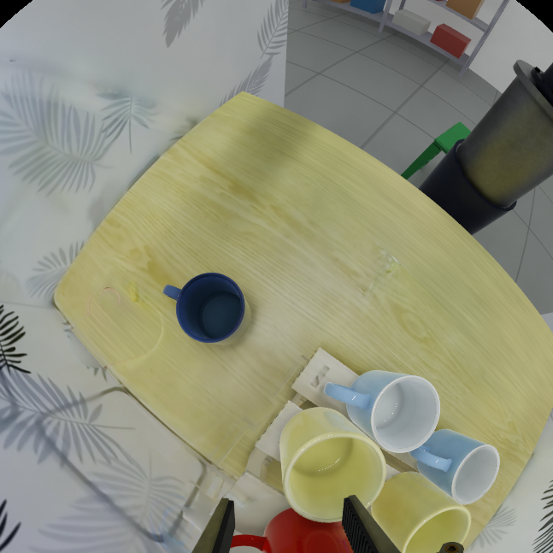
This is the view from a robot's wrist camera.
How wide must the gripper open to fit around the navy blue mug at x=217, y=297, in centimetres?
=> 8 cm
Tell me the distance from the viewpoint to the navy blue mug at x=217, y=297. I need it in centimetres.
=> 39 cm
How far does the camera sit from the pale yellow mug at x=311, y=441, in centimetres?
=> 18 cm
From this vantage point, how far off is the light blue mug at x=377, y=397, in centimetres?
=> 24 cm
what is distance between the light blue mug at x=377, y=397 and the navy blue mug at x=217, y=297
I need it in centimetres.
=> 26 cm
